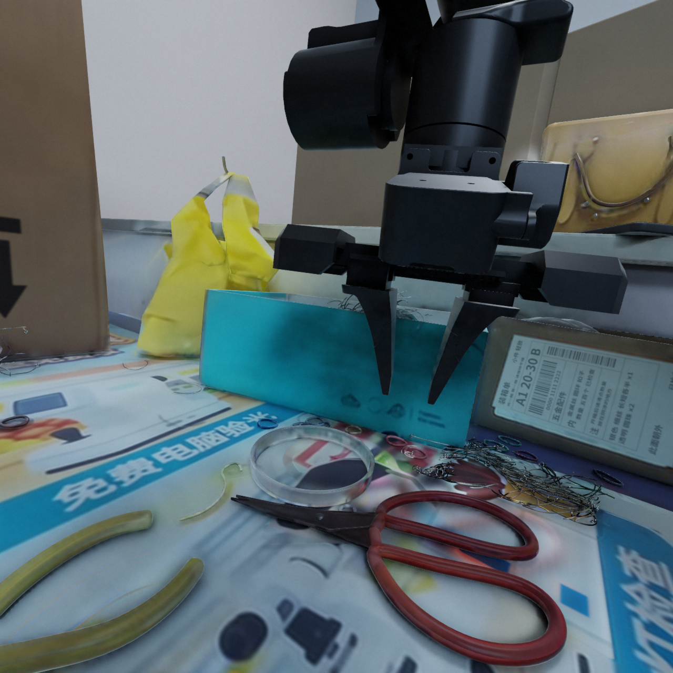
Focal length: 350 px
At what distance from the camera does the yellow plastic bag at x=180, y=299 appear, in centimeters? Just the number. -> 45.6
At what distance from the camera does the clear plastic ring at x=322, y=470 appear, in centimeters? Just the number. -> 23.8
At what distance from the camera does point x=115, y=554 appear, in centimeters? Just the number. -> 15.9
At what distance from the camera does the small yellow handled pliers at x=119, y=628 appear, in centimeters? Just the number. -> 12.0
